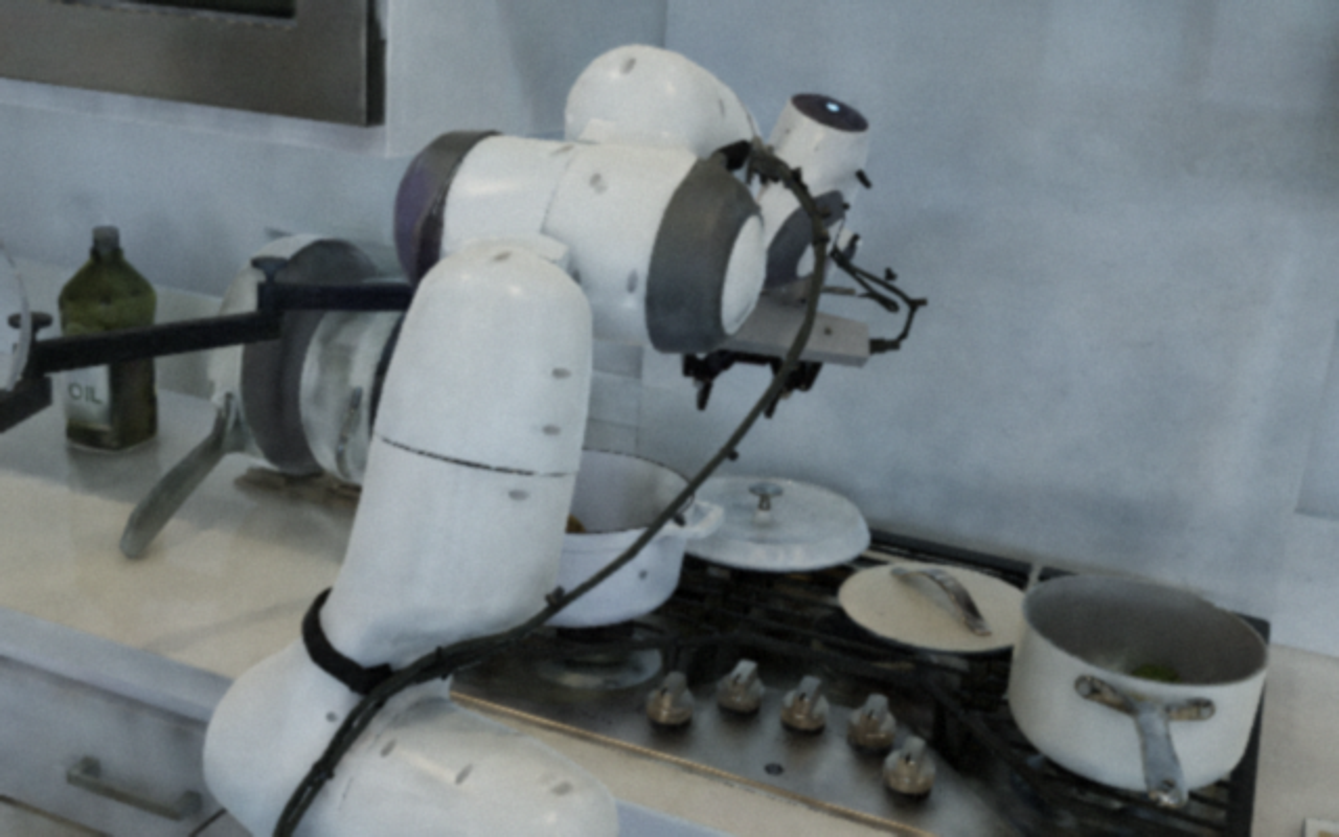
measured distance the hob grate at pixel <967, 727> to the cream pot lid at pixel <967, 624>:
17 centimetres
width of the white pot at pixel <1074, 687>:
19 centimetres
depth at the hob grate at pixel <967, 727>:
124 centimetres
the cream pot lid at pixel <967, 624> depth from viewpoint:
139 centimetres
